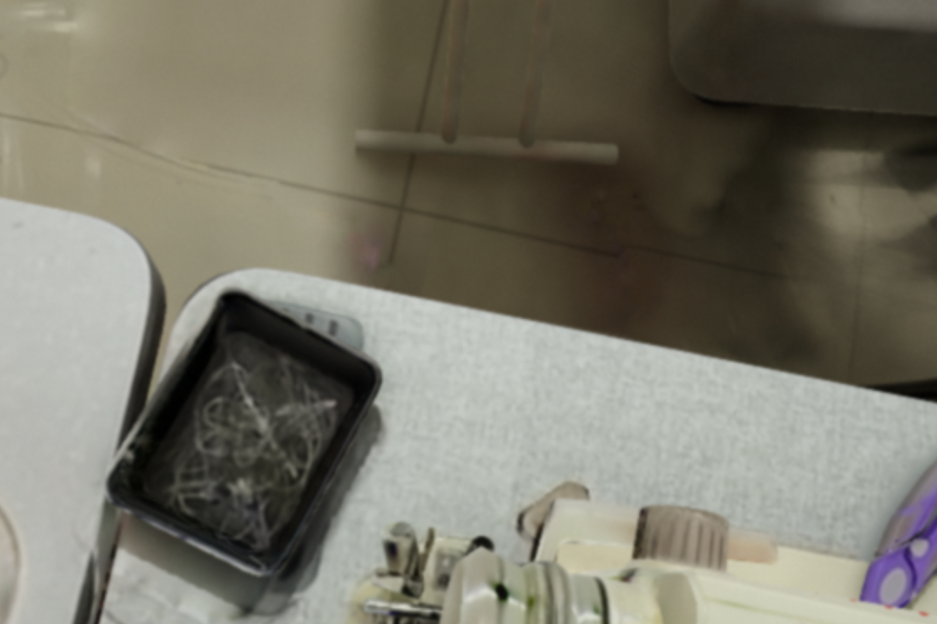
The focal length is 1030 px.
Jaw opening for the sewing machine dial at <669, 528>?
21 millimetres

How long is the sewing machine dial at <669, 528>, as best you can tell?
35 millimetres

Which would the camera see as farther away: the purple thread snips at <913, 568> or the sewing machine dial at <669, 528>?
the purple thread snips

